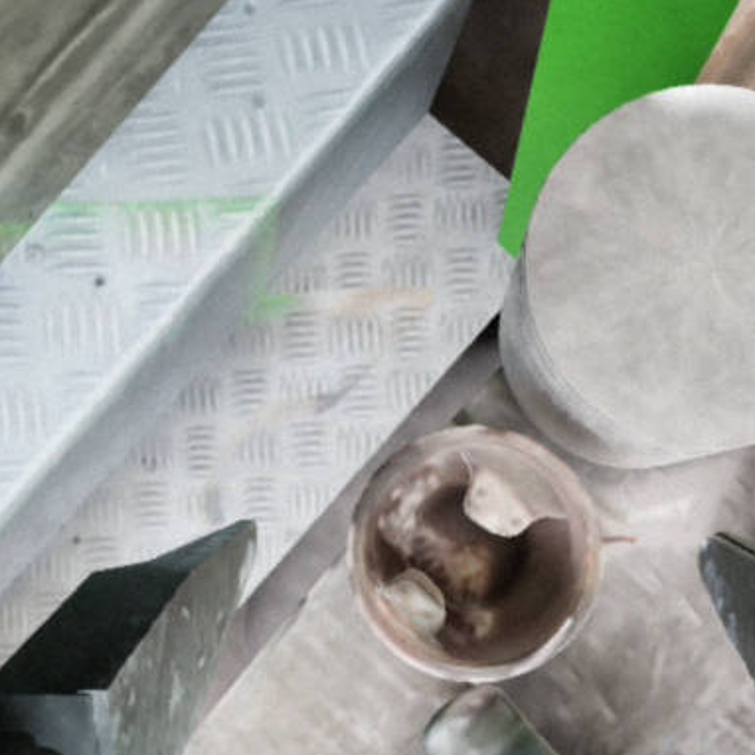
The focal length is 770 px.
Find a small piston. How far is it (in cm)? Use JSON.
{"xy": [451, 534], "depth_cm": 21.4}
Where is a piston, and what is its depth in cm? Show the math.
Location: (635, 342)
Opposite edges: (649, 92), (730, 448)
Size in the image = sqrt((730 - 649)^2 + (448 - 92)^2) = 365 px
Actual size: about 7.6 cm
Distance = focal length * actual size / size in the image = 770 * 7.6 / 365 = 16.0 cm
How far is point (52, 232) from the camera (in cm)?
33.8
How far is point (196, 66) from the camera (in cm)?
33.7
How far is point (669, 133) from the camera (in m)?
0.161
